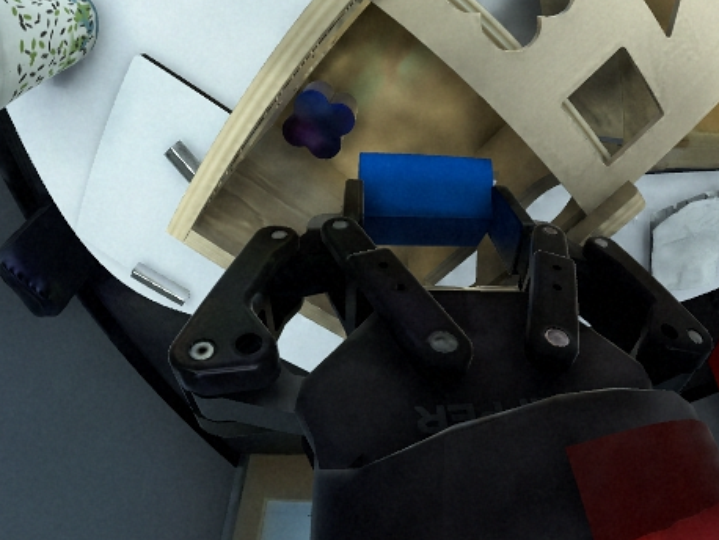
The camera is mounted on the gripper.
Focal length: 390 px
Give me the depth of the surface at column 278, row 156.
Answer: 229 mm
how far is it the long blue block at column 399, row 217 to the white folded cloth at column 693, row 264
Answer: 348 mm
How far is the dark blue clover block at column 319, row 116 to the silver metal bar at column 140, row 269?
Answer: 235 mm
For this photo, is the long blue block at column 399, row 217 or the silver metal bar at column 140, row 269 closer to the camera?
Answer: the long blue block
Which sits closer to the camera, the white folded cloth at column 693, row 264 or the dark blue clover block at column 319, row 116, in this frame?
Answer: the dark blue clover block
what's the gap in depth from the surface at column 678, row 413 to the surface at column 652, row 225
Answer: 247 mm
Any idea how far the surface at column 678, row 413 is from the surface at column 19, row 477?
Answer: 1698 mm
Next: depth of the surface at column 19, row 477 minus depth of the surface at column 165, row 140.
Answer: 624 mm
